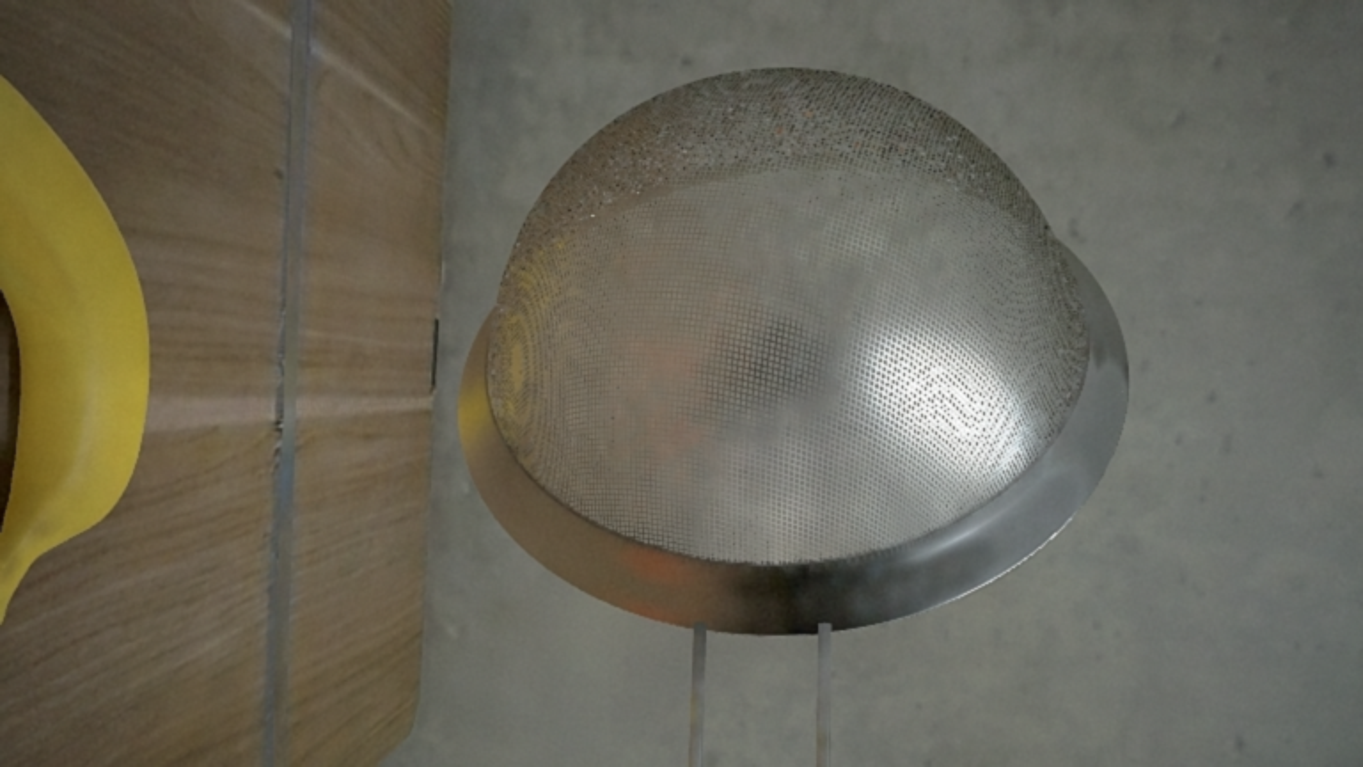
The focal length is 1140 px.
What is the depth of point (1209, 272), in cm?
72.3
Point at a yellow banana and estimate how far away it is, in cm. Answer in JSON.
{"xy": [94, 393], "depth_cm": 33.6}
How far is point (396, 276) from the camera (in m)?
0.671
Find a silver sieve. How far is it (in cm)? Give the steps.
Location: (863, 586)
Edge pixels: (576, 587), (998, 156)
Span in pixels = √((998 - 576)² + (587 - 156)²) = 603 px
Real span ≈ 10.7 cm
Depth = focal length × real span / span in pixels = 1140 × 10.7 / 603 = 20.2 cm
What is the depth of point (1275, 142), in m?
0.721
